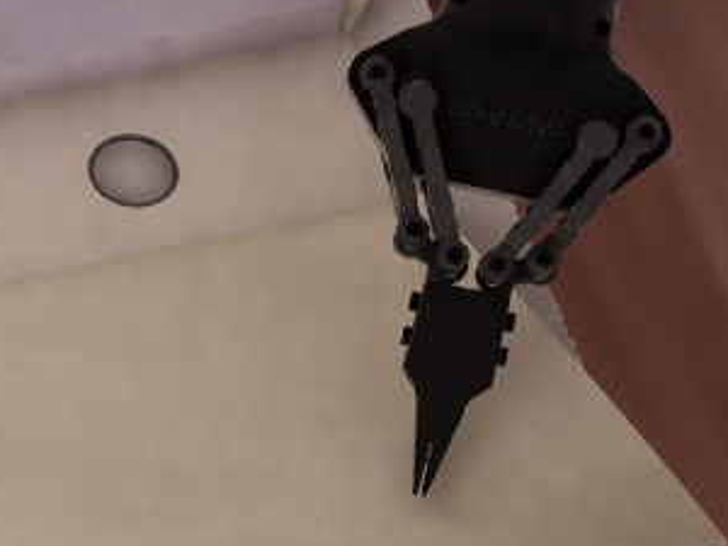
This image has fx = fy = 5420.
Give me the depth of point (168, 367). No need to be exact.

1.6 m.

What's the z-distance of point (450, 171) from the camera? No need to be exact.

1.5 m.

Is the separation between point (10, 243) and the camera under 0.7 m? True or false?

False.

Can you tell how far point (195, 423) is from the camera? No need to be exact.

1.6 m.

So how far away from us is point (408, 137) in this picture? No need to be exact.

1.5 m.

